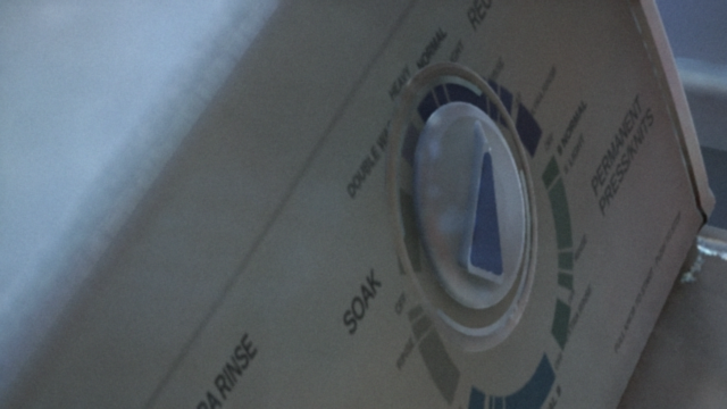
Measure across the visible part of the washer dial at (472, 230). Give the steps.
Physical size ≈ 5.2 cm
Endpoints: (451, 102), (485, 307)
Size in pixels = √((485 − 451)² + (307 − 102)²) = 208 px
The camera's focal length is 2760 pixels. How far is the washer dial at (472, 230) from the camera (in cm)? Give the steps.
Distance = focal length × physical size / size in pixels = 2760 × 5.2 / 208 = 69.0 cm
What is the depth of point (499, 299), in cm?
69.4
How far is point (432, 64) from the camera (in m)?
0.69
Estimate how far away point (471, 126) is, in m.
0.69
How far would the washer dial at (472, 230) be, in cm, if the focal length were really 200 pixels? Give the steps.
Distance = focal length × physical size / size in pixels = 200 × 5.2 / 208 = 5.0 cm
